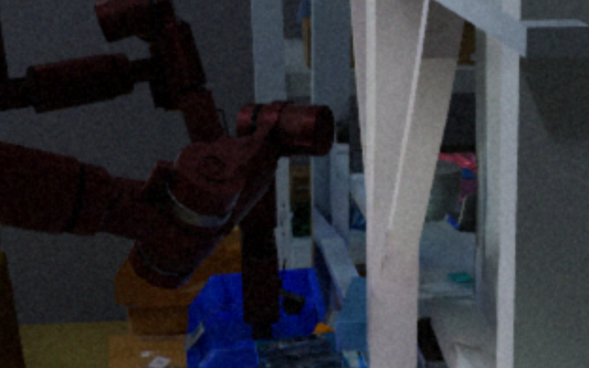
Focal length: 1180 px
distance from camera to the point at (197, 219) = 106.8 centimetres
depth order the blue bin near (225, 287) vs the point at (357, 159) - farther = the point at (357, 159)
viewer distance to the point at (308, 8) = 242.6 centimetres
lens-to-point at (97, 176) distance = 105.8 centimetres
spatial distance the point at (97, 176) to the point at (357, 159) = 147.6 centimetres
